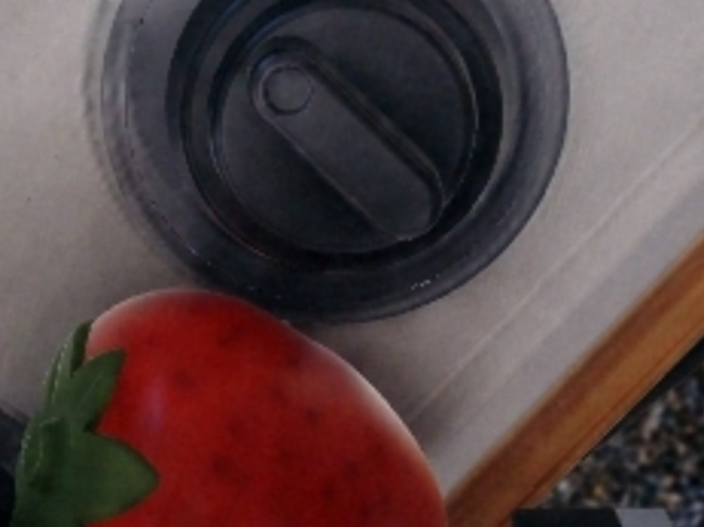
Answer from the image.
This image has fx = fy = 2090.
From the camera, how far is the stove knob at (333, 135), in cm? Maybe 20.0 cm.
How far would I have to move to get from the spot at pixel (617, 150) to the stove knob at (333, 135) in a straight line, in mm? They're about 39 mm apart.
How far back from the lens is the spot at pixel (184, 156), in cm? The spot at pixel (184, 156) sits about 21.3 cm away.
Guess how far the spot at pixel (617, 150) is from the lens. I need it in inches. 8.8 in, roughly.
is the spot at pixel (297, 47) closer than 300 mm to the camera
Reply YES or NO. YES
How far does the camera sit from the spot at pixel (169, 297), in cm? 20.6 cm.
